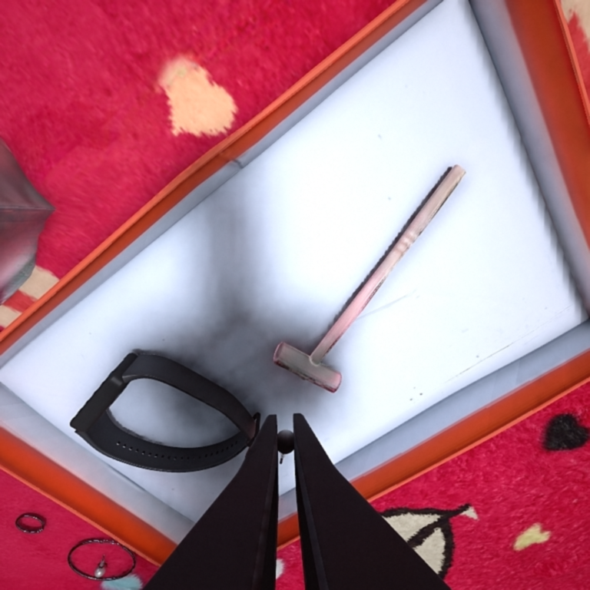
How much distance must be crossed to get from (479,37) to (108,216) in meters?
0.177

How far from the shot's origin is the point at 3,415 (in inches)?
5.94

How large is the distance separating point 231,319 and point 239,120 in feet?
0.317

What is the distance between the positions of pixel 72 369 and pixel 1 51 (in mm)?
146

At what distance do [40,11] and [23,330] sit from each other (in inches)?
5.05

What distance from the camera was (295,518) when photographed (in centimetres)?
18.2

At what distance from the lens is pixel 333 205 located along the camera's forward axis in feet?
0.450

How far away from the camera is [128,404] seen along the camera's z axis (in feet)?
0.549

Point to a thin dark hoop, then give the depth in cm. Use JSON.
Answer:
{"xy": [100, 578], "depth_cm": 22.4}

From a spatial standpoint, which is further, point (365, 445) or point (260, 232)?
point (365, 445)

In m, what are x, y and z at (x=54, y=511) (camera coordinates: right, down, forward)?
(-0.169, 0.153, 0.198)

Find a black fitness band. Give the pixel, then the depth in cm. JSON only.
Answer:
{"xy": [181, 378], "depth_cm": 14.8}

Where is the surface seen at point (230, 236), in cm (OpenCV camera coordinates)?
(-3.2, -2.9, 13.9)

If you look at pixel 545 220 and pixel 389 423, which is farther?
pixel 389 423

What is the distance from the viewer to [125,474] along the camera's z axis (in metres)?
0.183

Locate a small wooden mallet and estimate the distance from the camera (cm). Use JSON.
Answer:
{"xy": [287, 356], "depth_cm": 15.2}

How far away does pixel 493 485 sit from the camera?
0.217m

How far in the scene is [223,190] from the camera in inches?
5.16

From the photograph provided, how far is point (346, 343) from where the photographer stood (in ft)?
0.540

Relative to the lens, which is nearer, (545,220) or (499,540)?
(545,220)
